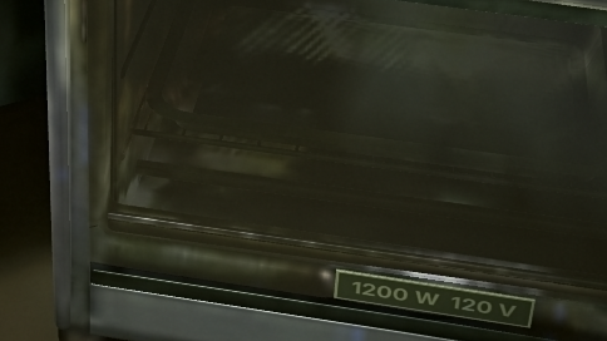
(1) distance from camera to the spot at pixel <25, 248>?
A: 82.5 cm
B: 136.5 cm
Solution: A
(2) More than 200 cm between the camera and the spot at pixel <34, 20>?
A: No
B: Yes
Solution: A
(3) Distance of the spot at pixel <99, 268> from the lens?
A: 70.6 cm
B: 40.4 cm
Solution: A
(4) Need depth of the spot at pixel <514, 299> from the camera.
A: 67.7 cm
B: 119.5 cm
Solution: A
